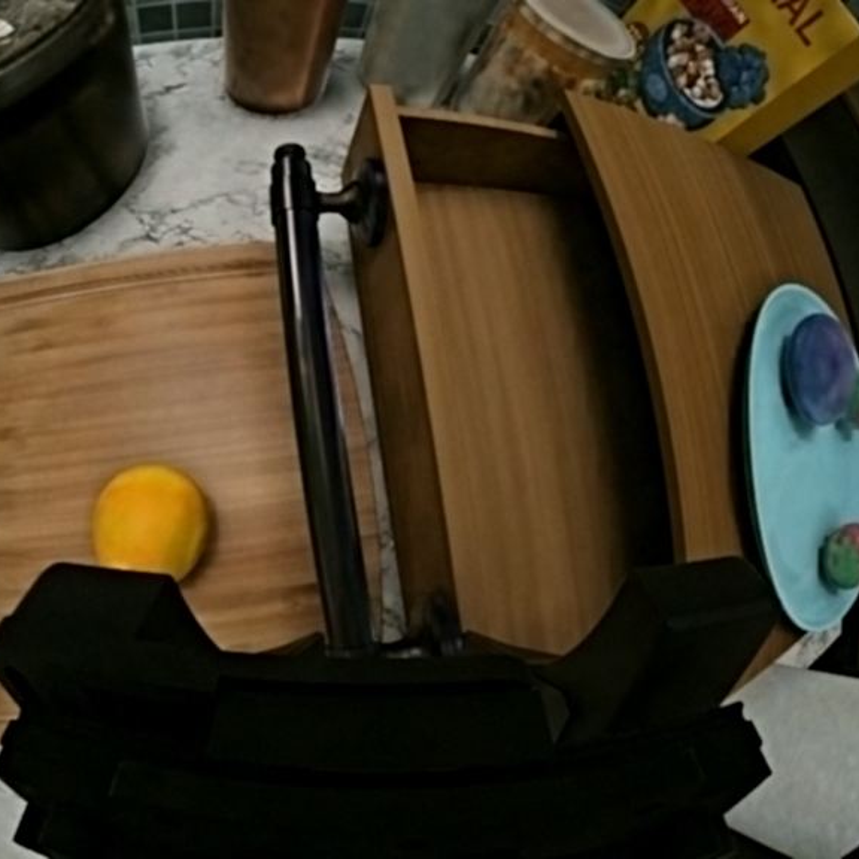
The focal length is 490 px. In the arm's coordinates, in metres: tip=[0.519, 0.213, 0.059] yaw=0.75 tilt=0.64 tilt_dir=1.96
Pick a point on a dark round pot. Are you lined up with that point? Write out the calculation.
Dark round pot: at (5, 161)
Going straight down, the gripper lands at: (361, 610)
Gap right in the picture ≈ -0.201 m
Gap up in the picture ≈ 0.216 m
Picture right, in the arm's axes = (cos(yaw), sin(yaw)) = (cos(0.75), sin(0.75)) = (0.732, 0.682)
Picture up, in the arm's axes = (-sin(yaw), cos(yaw)) = (-0.682, 0.732)
Move = gap right × picture right + gap up × picture up = -0.201 × (0.732, 0.682) + 0.216 × (-0.682, 0.732) = (-0.294, 0.021) m
Goal = tip + move = (0.519, 0.213) + (-0.294, 0.021) = (0.225, 0.234) m
Length of the move = √((-0.294)² + 0.021²) = 0.295 m
Lined up (within 0.02 m)? 0.295 ≥ 0.02, so no
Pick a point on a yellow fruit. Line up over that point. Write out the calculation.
Yellow fruit: at (151, 501)
Going straight down, the gripper lands at: (361, 610)
Gap right in the picture ≈ -0.094 m
Gap up in the picture ≈ 0.045 m
Picture right, in the arm's axes = (cos(yaw), sin(yaw)) = (cos(0.75), sin(0.75)) = (0.732, 0.682)
Picture up, in the arm's axes = (-sin(yaw), cos(yaw)) = (-0.682, 0.732)
Move = gap right × picture right + gap up × picture up = -0.094 × (0.732, 0.682) + 0.045 × (-0.682, 0.732) = (-0.099, -0.031) m
Goal = tip + move = (0.519, 0.213) + (-0.099, -0.031) = (0.420, 0.182) m
Length of the move = √((-0.099)² + (-0.031)²) = 0.104 m
Lined up already (within 0.02 m)? 0.104 ≥ 0.02, so no
